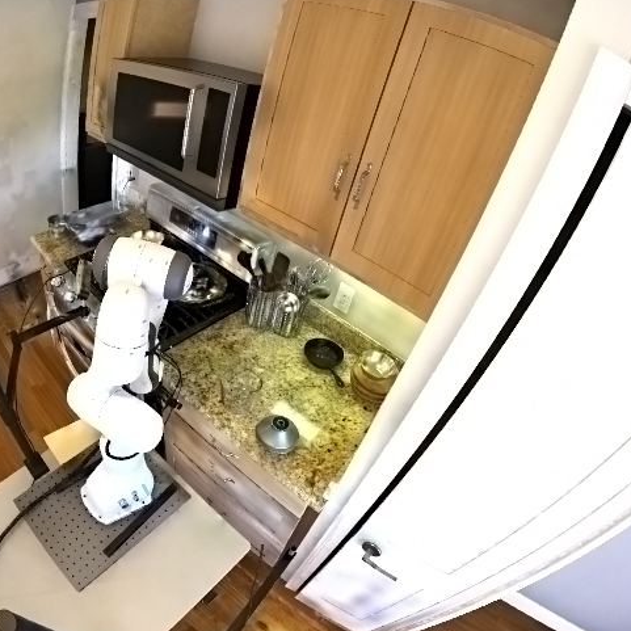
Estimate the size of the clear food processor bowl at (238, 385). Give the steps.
Physical size ≈ 16.1 cm
Edges: (242, 365), (242, 414)
Apparent size = 414 - 365 = 49 px
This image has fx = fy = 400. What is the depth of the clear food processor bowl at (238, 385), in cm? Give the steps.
Depth = focal length × physical size / apparent size = 400 × 16.1 / 49 = 131.4 cm
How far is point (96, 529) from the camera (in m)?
0.871
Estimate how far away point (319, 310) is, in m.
1.608
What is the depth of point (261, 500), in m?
1.323
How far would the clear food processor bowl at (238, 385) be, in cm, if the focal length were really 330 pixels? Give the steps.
Depth = focal length × physical size / apparent size = 330 × 16.1 / 49 = 108.4 cm
